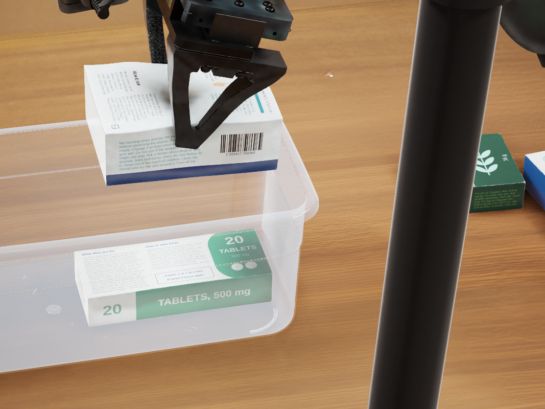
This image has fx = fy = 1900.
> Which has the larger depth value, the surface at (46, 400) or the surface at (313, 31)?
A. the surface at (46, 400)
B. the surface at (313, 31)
B
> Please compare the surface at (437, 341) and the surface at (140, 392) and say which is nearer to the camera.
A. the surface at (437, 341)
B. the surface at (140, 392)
A
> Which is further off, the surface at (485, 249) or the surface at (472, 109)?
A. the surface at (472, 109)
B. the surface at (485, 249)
B
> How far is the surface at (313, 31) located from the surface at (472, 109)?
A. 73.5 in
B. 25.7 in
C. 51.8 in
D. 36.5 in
D
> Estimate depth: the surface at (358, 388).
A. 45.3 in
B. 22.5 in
A
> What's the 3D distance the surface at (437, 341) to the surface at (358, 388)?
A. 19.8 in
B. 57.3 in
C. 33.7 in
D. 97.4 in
A
